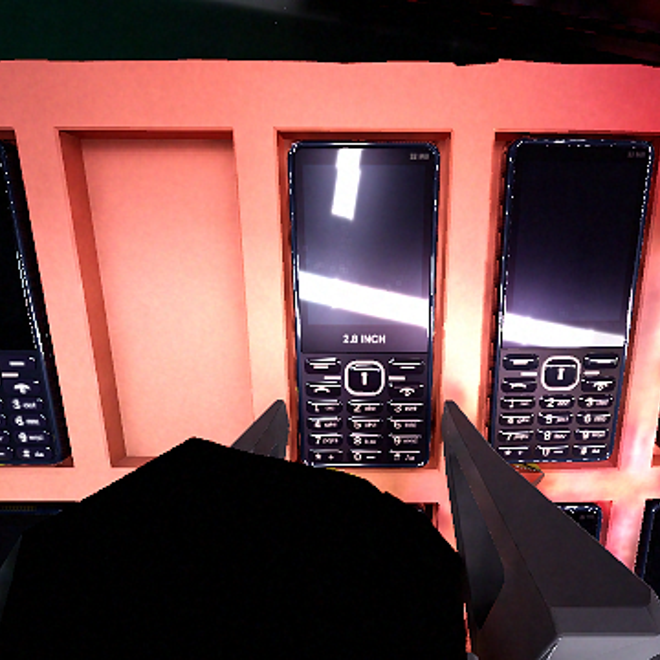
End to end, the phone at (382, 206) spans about 12.5cm.
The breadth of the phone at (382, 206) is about 5.4cm.
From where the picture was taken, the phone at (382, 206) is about 13.2cm away.
